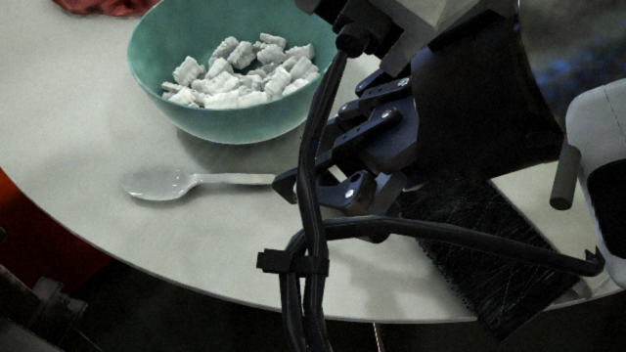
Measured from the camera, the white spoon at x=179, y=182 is 39.0 cm away.
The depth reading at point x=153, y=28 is 42.4 cm.
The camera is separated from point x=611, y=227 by 16.1 cm.
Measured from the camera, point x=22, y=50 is 50.5 cm away.
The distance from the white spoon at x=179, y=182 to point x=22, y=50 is 25.7 cm.
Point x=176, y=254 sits 35.4 cm from the camera.
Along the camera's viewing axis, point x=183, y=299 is 113.5 cm out.
